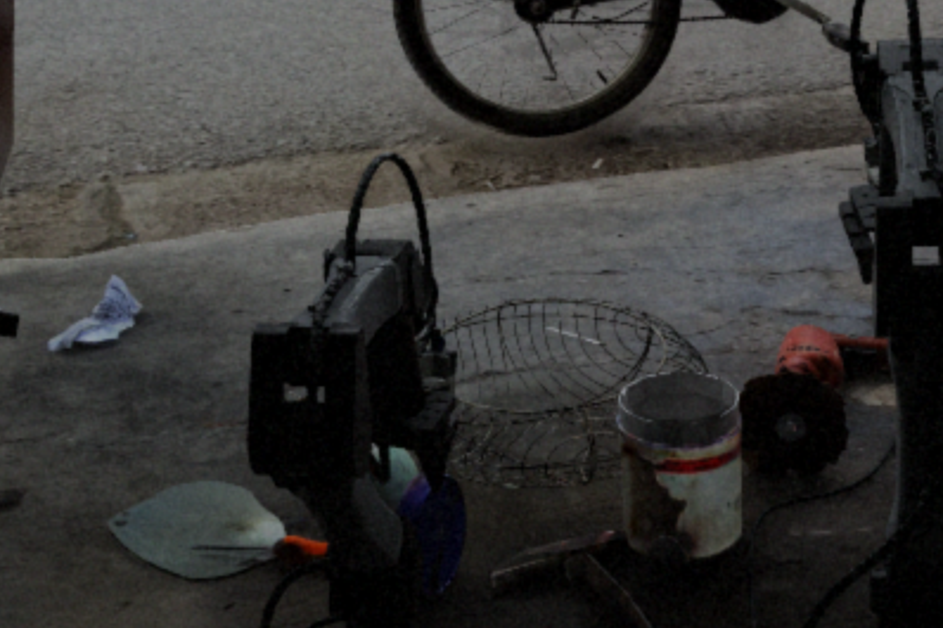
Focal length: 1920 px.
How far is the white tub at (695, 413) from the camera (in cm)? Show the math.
Physical size ≈ 19.8 cm
Edges: (678, 372), (678, 561)
Size in the image = 561 - 372 = 189 px
Distance from the camera = focal length * physical size / size in the image = 1920 * 19.8 / 189 = 201.1 cm
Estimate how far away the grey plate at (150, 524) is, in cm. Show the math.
Physical size ≈ 16.1 cm
Edges: (133, 554), (267, 509)
Size in the image = sqrt((267 - 133)^2 + (554 - 509)^2) = 141 px
Distance from the camera = focal length * physical size / size in the image = 1920 * 16.1 / 141 = 219.2 cm
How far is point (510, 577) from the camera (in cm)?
196.5
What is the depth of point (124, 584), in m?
2.038
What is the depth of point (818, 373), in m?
2.247
